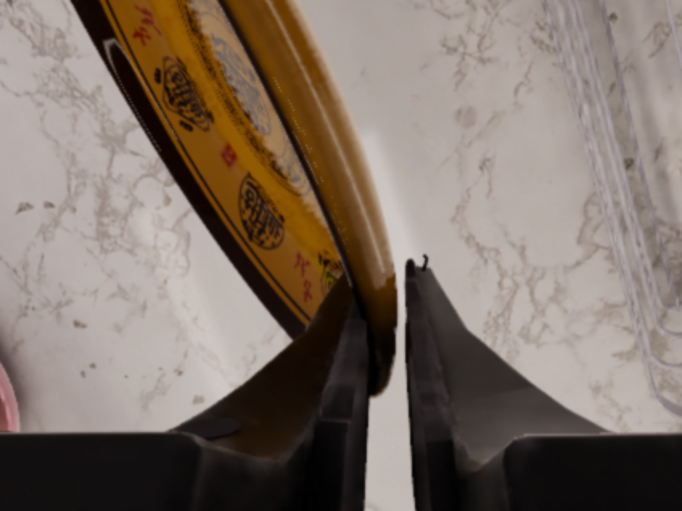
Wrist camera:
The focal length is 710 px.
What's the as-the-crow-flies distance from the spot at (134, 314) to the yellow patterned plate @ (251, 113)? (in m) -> Best guess: 0.393m.
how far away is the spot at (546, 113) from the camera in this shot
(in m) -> Approximately 0.407m.
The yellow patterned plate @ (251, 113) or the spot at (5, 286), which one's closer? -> The yellow patterned plate @ (251, 113) sits closer.
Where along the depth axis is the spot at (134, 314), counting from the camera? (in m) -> The depth is 0.534m.
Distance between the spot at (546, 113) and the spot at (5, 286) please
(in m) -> They're about 0.413m apart.
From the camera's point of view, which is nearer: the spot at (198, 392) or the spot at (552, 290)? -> The spot at (552, 290).
